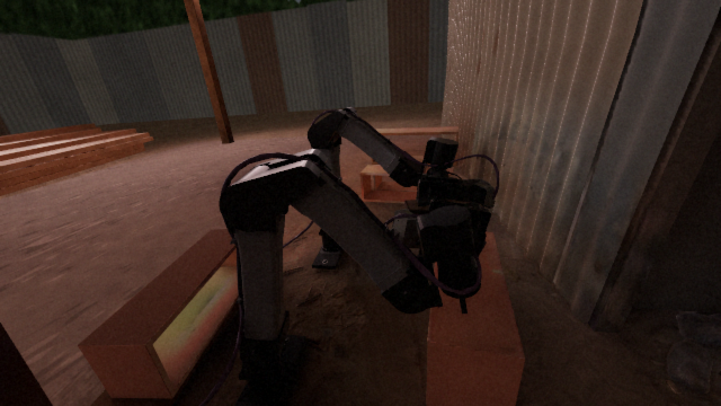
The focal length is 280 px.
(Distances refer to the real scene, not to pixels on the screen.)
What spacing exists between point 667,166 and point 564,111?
11.24 inches

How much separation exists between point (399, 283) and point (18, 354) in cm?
42.1

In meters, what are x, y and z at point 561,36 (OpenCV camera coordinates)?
(0.507, -0.419, 0.712)

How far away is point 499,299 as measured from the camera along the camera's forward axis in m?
0.481

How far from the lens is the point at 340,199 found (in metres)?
0.351

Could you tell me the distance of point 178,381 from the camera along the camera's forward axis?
1.669 feet

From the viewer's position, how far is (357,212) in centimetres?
36.5

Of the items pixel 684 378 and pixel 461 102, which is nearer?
pixel 684 378

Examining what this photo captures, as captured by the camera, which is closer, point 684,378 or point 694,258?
point 684,378

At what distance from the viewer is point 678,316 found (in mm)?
545

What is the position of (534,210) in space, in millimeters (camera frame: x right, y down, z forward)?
(506, 21, 822)

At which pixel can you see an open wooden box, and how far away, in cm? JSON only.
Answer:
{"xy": [418, 132], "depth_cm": 124.3}

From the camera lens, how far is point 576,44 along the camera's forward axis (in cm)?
65.6

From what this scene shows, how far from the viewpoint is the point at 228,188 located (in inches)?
12.75

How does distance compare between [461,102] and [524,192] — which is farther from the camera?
[461,102]

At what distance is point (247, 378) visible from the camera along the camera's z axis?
45.5 cm

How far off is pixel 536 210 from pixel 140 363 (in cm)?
96.3

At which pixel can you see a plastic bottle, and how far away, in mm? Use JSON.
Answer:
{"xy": [684, 356], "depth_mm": 488}

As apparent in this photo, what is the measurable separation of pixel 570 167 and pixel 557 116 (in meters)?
0.158
